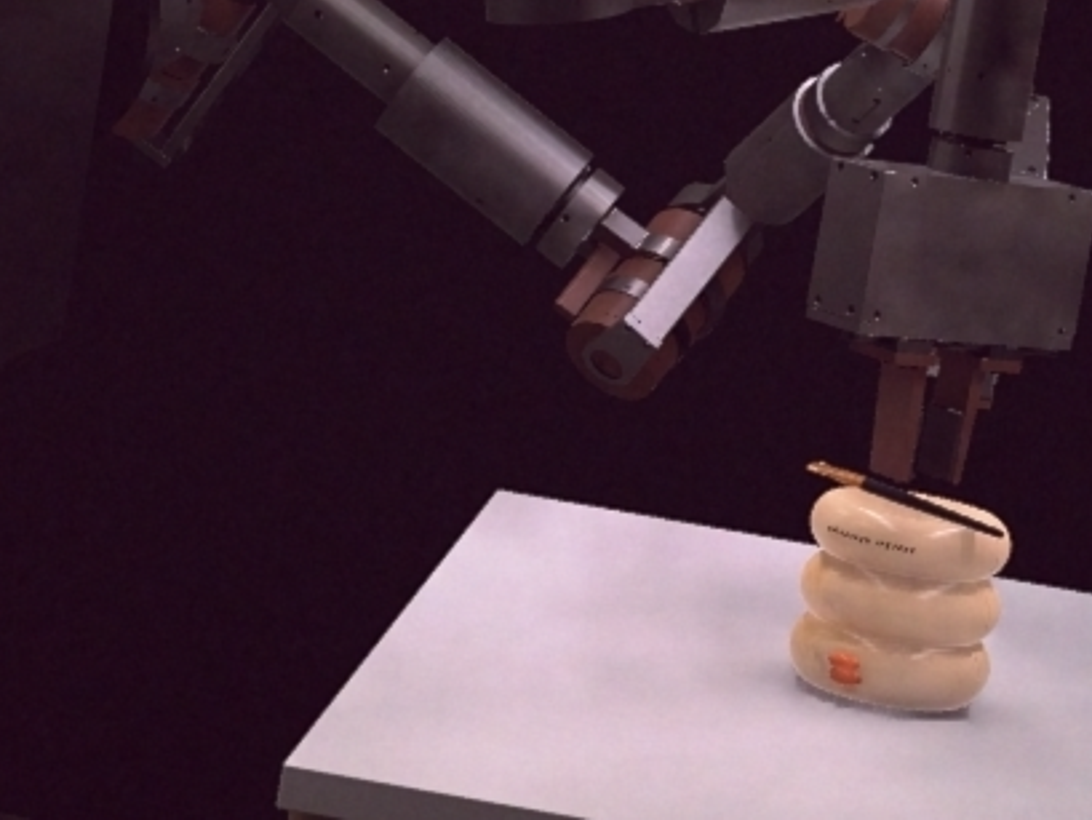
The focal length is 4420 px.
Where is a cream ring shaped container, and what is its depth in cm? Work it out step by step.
Location: (895, 599)
Edge pixels: (798, 581), (998, 617)
Size in the image = √((998 - 798)² + (617 - 581)²) = 203 px
Real size ≈ 10.3 cm
Distance = focal length · real size / size in the image = 4420 · 10.3 / 203 = 224.3 cm
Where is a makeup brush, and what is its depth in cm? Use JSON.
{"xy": [845, 474], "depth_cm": 229.4}
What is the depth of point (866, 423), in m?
3.50
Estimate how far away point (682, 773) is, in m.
2.01
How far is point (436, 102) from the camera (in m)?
2.79
